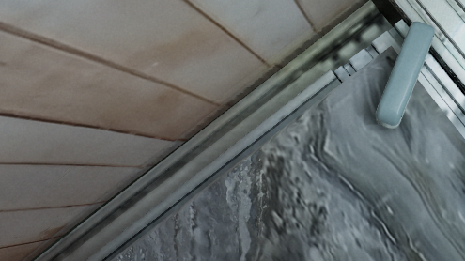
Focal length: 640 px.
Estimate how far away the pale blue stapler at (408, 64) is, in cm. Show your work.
Real size ≈ 10.8 cm
Endpoints: (384, 126), (425, 23)
Size in the image = √((425 − 384)² + (126 − 23)²) = 111 px
Distance = focal length × real size ÷ size in the image = 640 × 10.8 ÷ 111 = 62.3 cm
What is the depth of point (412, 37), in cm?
60.8
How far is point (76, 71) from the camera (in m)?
0.442
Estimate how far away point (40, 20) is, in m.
0.361
